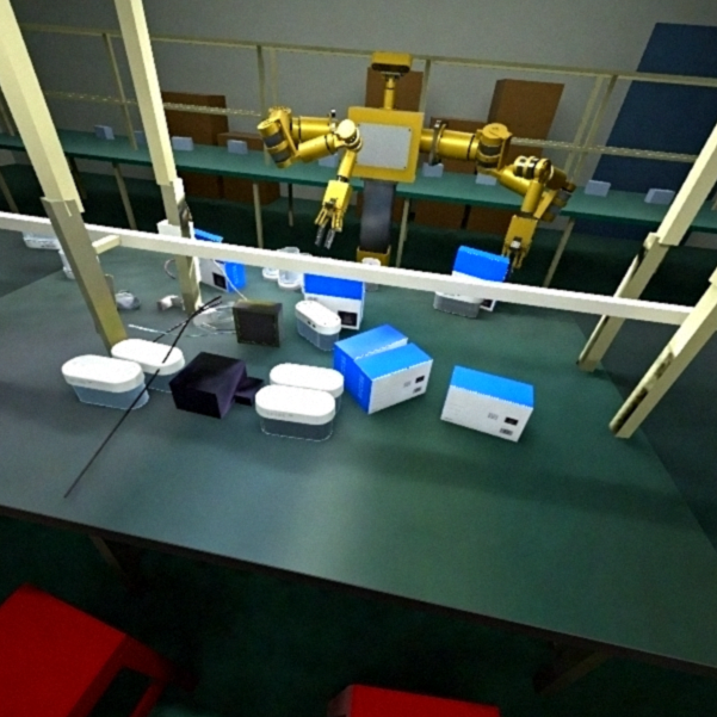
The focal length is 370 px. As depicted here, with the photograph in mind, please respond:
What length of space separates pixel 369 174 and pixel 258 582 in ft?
5.53

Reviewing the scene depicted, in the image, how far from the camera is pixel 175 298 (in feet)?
4.14

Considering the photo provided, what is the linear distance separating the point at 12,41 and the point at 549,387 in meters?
1.34

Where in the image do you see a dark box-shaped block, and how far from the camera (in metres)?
[206,396], 0.832 metres

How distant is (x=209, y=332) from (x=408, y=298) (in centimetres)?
75.1

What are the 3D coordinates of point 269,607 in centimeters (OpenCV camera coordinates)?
(-29.8, 83.0, 120.6)

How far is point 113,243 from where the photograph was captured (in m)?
0.87

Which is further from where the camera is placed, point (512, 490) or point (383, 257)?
point (383, 257)

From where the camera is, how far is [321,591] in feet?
4.13

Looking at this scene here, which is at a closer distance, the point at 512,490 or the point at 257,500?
the point at 257,500

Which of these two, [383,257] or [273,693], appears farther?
[383,257]

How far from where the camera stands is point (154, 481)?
2.366 feet

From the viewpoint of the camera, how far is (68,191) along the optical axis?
722mm

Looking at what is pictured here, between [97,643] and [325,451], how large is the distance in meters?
0.60

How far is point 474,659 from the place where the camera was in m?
1.14

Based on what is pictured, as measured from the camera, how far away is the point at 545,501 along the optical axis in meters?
0.75

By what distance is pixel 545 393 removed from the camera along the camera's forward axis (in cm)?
103.9

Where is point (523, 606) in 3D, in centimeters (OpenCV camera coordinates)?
(26.7, 40.2, 58.7)
